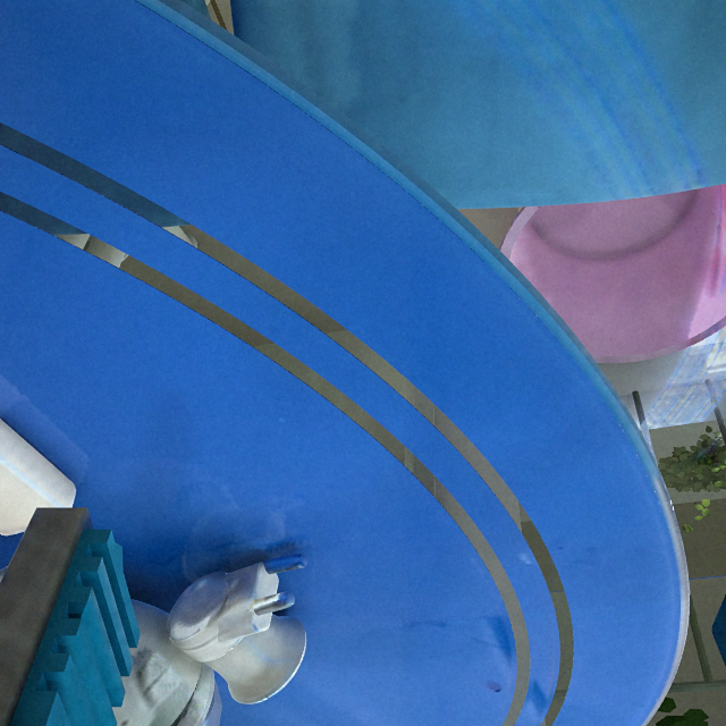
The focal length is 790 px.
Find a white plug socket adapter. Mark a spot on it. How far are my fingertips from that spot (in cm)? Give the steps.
Where the fingertips would meet: pixel (429, 576), depth ≈ 9.8 cm
White plug socket adapter: pixel (256, 664), depth ≈ 33.8 cm
Forward = object depth − fingertip depth = 33.8 − 9.8 = 24.0 cm
Right of the fingertips ≈ -5.3 cm
Down from the fingertips ≈ 10.2 cm
Straight-line distance = √(forward² + right² + down²) = √(24.0² + (-5.3)² + 10.2²) = 26.6 cm
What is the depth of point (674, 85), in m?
0.489
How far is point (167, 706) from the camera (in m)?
0.324
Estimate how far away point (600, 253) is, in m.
1.162
